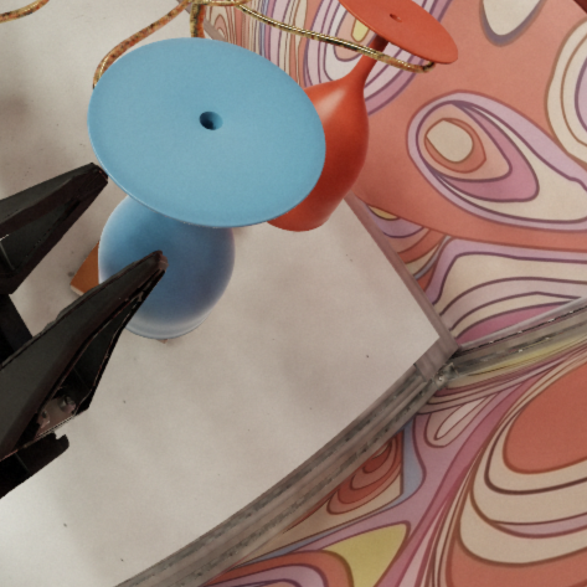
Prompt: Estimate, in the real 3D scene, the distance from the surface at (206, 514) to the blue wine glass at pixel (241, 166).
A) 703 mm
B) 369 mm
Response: B)

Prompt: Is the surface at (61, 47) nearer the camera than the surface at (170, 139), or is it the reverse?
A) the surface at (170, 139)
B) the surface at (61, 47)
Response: A)

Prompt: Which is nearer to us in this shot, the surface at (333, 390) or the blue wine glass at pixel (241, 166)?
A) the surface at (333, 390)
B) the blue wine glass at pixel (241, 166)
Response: B)

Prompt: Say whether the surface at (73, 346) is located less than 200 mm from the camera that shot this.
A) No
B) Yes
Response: B)

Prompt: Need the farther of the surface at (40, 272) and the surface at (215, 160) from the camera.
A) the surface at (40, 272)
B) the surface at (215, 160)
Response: A)

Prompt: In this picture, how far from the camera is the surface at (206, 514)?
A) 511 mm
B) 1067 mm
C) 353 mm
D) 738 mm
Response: C)

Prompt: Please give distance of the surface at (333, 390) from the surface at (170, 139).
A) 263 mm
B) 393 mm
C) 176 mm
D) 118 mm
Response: B)

